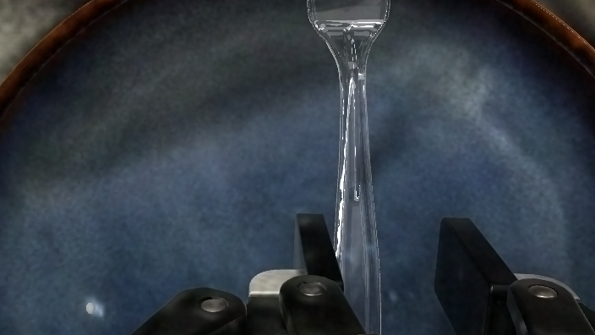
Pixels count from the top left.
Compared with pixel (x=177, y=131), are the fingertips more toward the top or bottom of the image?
bottom
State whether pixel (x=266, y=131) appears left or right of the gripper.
left
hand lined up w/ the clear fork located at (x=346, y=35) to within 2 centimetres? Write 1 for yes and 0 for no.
0
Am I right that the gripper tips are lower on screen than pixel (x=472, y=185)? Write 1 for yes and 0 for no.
1
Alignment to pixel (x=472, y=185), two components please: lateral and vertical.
3.6 centimetres to the right, 0.5 centimetres up
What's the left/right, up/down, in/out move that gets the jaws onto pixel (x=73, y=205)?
8.6 centimetres to the left, 0.1 centimetres up, 3.2 centimetres forward
